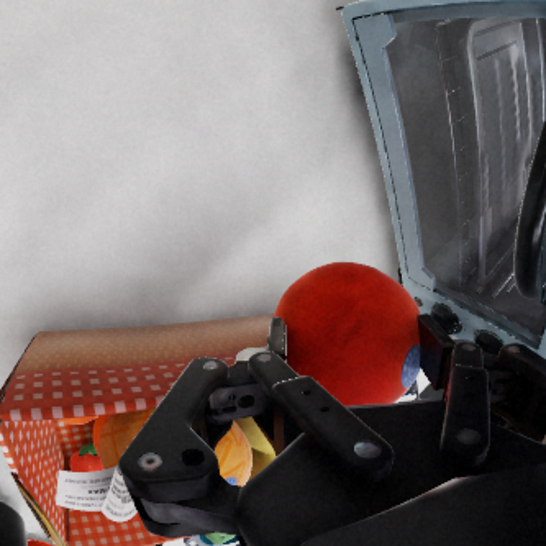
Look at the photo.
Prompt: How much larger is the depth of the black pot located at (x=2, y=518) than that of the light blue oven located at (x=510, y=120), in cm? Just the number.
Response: 5.6

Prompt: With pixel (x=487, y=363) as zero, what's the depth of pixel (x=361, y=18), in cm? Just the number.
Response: 7.0

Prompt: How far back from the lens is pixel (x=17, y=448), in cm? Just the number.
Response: 14.1

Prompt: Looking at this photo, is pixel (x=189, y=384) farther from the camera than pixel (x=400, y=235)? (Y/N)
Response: N.

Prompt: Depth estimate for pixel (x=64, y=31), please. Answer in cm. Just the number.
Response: 14.3

